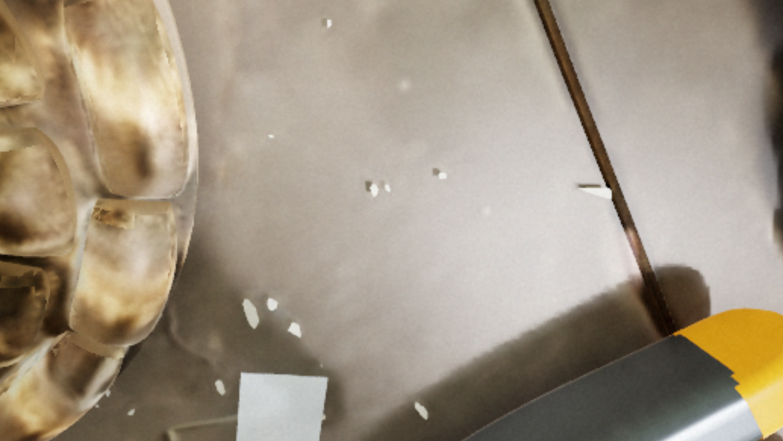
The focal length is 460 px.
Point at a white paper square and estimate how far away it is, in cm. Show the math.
Position in the image: (294, 423)
Edge pixels: (239, 410), (322, 414)
Apparent size = √((322 - 239)² + (414 - 410)²) = 83 px
True size ≈ 1.9 cm
Distance from the camera = focal length × true size / apparent size = 460 × 1.9 / 83 = 10.5 cm
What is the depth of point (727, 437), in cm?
8.4
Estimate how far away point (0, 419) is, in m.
0.077
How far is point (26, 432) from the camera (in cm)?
7.7
